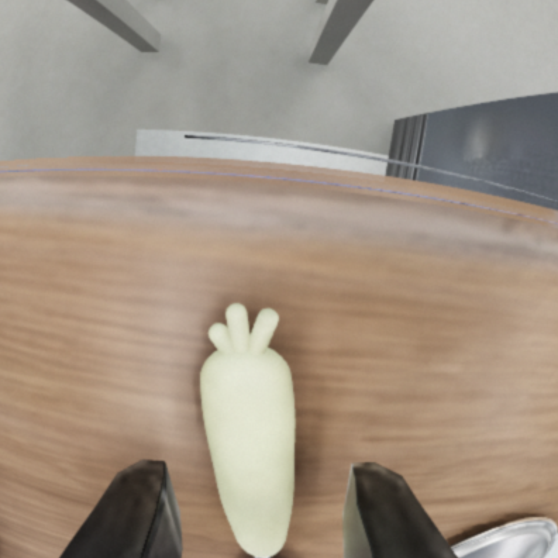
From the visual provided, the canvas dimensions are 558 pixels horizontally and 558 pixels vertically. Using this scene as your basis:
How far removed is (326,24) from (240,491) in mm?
564

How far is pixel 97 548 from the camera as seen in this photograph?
52mm

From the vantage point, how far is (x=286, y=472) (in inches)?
3.61

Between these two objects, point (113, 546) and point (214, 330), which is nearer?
point (113, 546)

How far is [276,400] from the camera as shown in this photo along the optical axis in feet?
0.270

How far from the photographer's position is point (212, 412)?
84 millimetres

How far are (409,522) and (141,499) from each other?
0.174ft

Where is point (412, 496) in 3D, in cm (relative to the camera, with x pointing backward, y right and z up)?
(-6.7, 2.8, -4.4)

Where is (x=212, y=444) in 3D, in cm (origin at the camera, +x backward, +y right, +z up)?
(-8.9, -1.7, -4.1)

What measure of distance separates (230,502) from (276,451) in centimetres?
2.6

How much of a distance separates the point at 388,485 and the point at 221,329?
0.049 metres

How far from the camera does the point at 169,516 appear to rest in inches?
2.73

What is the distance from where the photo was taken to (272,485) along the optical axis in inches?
3.56

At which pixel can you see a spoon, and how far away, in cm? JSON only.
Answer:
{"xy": [255, 433], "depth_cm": 8.3}

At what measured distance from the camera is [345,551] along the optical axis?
7.3 centimetres

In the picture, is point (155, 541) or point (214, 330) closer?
point (155, 541)

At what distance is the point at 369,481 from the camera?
72mm
